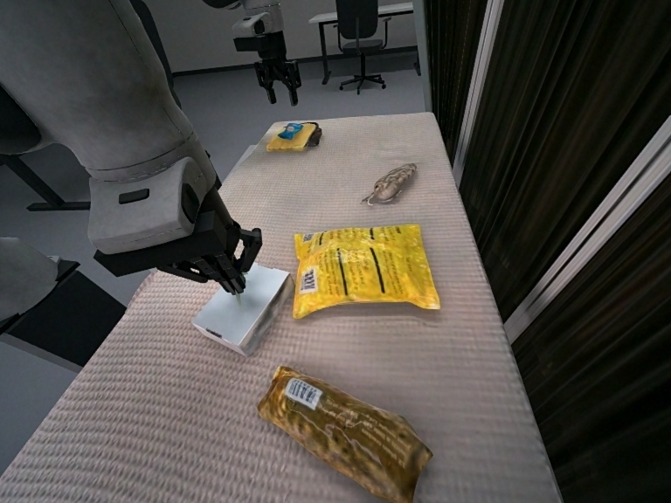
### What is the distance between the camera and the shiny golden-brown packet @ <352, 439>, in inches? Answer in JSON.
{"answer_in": 9.8}

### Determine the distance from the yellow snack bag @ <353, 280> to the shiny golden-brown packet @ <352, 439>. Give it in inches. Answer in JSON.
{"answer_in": 7.7}

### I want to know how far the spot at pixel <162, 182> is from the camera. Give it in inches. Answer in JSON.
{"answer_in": 7.7}

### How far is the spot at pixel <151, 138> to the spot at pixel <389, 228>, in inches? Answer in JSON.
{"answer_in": 14.5}

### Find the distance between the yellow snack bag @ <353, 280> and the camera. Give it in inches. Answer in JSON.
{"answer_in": 15.2}

